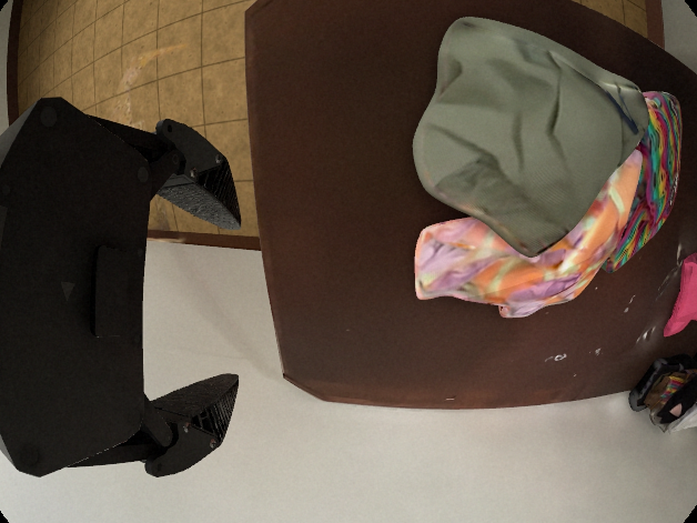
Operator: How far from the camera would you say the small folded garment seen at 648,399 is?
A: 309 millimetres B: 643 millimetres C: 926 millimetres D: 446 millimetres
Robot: D
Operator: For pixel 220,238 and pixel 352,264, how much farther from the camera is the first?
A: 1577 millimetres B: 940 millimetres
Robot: B
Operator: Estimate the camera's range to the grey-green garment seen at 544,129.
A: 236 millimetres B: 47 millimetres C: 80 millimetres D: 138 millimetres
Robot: A
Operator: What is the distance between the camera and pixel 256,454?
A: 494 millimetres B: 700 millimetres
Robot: A
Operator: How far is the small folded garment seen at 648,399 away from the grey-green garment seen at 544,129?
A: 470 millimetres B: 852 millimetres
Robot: B
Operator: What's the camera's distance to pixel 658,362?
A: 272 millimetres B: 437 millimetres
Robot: B
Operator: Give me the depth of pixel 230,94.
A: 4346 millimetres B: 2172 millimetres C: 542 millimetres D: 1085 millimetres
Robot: D
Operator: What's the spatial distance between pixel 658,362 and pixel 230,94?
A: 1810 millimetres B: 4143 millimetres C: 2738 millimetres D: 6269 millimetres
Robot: A
